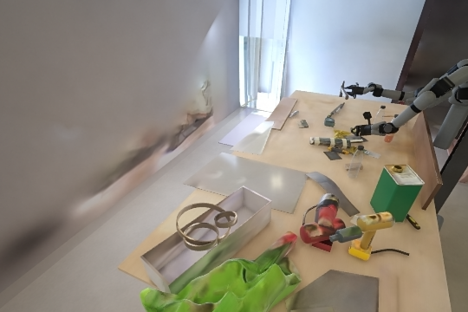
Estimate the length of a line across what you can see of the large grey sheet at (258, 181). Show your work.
Actual span ≈ 61.9 cm
Opposite edges: (203, 167), (301, 193)
Span in pixels = √((301 − 203)² + (193 − 167)²) = 101 px
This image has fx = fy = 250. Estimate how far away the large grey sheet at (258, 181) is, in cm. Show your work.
Depth = focal length × actual span ÷ span in pixels = 250 × 61.9 ÷ 101 = 153.2 cm
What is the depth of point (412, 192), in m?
1.096
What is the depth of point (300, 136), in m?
1.906
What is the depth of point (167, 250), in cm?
99.2
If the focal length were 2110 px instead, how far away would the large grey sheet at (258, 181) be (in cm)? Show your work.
Depth = focal length × actual span ÷ span in pixels = 2110 × 61.9 ÷ 101 = 1293.2 cm
